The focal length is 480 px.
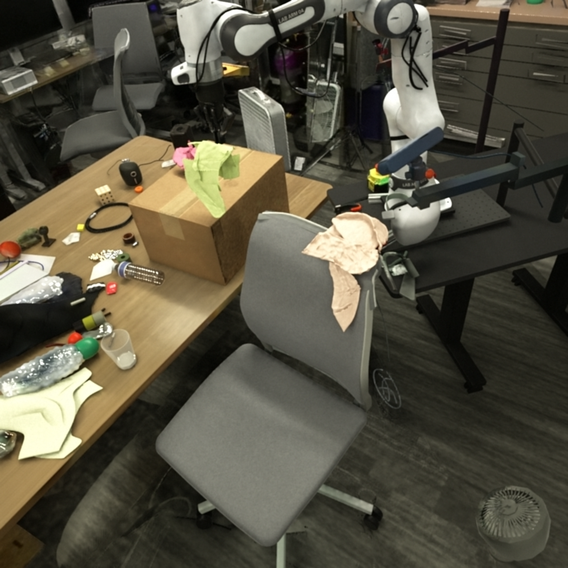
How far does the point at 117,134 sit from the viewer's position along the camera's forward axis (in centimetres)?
303.7

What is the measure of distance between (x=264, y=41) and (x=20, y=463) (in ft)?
4.056

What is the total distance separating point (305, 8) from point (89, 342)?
1105mm

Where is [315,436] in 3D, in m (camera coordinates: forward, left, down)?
(1.425, -0.093, 0.450)

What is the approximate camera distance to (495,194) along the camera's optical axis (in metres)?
1.774

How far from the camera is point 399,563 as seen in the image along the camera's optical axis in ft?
5.447

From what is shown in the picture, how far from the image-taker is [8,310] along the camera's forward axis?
1615 mm

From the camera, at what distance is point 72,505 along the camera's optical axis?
193.5 cm

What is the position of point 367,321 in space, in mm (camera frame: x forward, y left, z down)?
(1248, -214, 98)

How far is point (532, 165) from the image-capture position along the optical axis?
1.882m

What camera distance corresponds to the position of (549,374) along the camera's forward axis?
2117mm

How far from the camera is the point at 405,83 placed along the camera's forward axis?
136.2 centimetres

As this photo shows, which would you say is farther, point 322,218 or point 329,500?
point 322,218

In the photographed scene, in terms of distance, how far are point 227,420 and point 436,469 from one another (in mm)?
904

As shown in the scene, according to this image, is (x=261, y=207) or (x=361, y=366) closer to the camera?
(x=361, y=366)

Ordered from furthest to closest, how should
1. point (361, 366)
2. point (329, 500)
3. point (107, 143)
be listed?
point (107, 143) > point (329, 500) > point (361, 366)

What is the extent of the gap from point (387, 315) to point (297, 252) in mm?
1243
